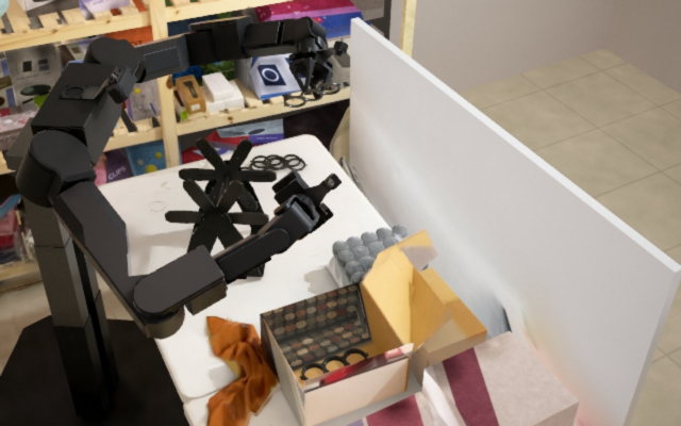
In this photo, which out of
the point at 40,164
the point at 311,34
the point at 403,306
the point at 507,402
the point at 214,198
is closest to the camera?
the point at 40,164

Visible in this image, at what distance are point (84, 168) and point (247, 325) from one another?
58.0cm

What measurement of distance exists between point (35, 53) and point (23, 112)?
0.637ft

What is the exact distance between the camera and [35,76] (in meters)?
2.93

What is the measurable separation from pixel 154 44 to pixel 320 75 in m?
0.41

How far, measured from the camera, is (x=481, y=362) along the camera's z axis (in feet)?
6.23

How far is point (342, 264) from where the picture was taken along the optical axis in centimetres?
220.9

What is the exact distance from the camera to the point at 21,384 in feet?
8.35

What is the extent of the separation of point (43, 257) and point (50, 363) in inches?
24.69

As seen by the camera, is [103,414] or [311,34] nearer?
[311,34]

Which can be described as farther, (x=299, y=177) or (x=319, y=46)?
(x=319, y=46)

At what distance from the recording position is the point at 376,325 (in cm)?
205.4

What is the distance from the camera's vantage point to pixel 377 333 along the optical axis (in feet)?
6.76

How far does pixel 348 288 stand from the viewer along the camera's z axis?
2.08 metres

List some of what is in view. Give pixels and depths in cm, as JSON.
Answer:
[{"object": "black star-shaped rack", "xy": [205, 231], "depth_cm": 216.9}, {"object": "open cardboard box", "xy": [367, 310], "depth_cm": 207.8}, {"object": "orange cloth", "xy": [252, 356], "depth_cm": 201.5}]

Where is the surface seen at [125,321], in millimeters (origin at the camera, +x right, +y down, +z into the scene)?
(-668, 335, 2749)

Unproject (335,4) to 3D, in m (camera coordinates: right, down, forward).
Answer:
(-0.017, -0.731, 3.114)

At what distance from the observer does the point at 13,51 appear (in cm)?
284.3
